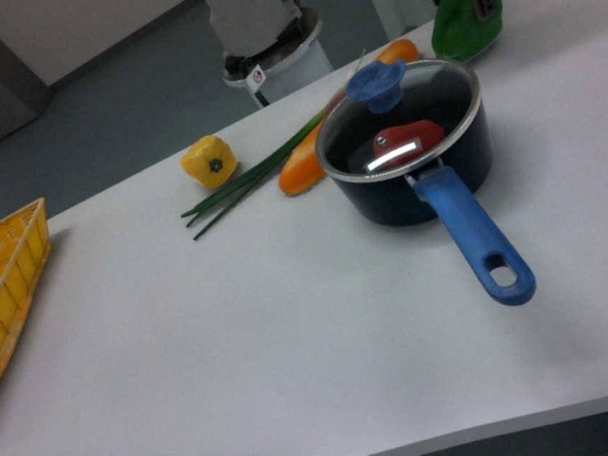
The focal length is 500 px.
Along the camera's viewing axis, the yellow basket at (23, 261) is 0.819 m out.
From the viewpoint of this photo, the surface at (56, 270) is 0.849 m away.
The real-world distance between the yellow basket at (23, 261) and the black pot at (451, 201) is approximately 0.722 m.
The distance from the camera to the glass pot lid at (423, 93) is 0.476 m.
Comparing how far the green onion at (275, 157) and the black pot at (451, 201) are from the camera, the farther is the green onion.
